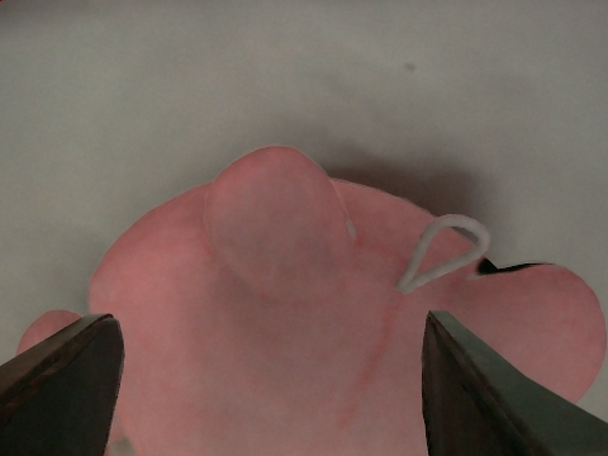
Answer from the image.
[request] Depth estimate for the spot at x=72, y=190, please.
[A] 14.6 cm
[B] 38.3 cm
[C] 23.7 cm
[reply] [C]
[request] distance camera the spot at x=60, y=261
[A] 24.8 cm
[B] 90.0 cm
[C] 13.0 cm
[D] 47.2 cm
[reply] [A]
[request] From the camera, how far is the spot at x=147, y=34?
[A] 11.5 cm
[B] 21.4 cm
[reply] [B]
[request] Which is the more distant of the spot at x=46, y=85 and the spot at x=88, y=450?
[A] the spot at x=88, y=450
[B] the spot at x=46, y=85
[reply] [B]
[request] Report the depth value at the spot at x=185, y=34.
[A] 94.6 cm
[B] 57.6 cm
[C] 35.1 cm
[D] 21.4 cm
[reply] [D]
